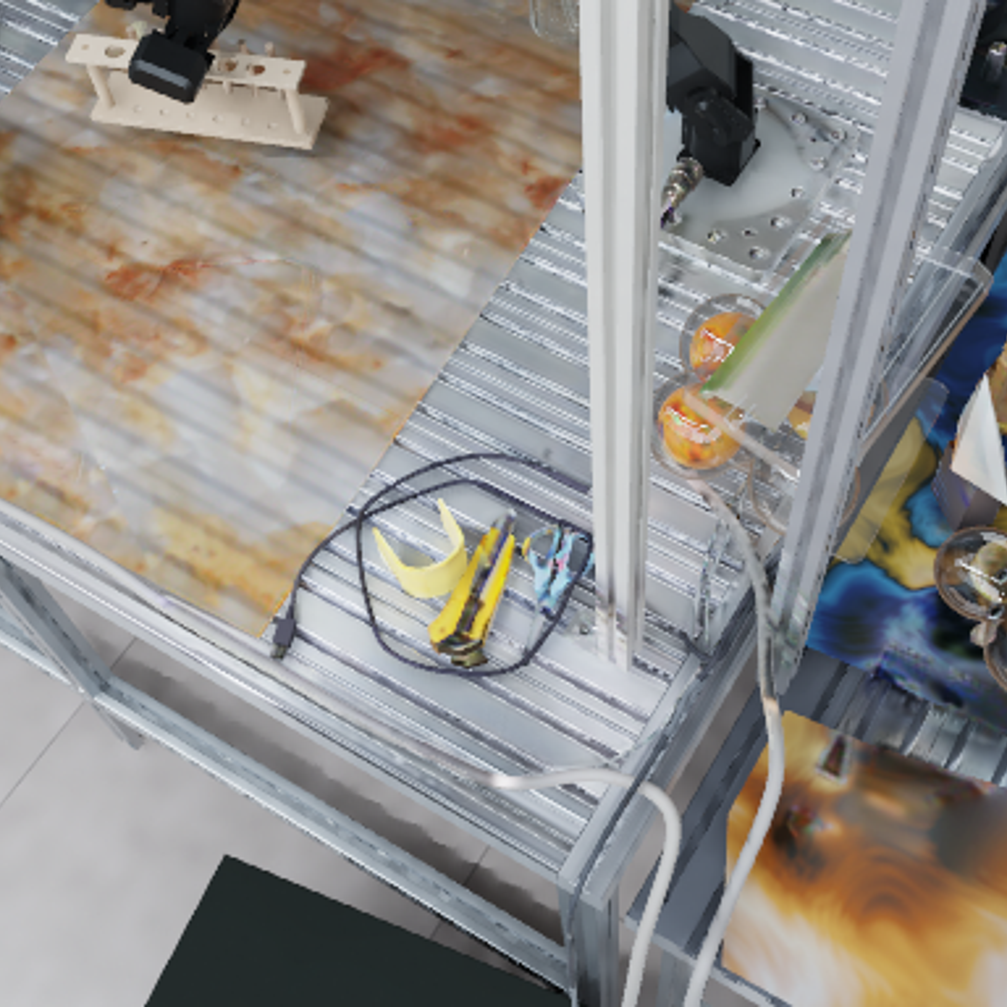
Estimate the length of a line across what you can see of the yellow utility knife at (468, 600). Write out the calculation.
Physical size ≈ 11.8 cm
Edge pixels: (452, 663), (485, 535)
Apparent size = √((485 − 452)² + (663 − 535)²) = 132 px
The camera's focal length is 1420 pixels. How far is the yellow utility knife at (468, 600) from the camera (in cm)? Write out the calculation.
Depth = focal length × physical size ÷ apparent size = 1420 × 11.8 ÷ 132 = 126.9 cm
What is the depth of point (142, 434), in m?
1.310
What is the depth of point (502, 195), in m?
1.441
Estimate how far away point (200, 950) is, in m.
1.421
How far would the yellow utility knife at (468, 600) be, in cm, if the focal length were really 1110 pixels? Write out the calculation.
Depth = focal length × physical size ÷ apparent size = 1110 × 11.8 ÷ 132 = 99.2 cm
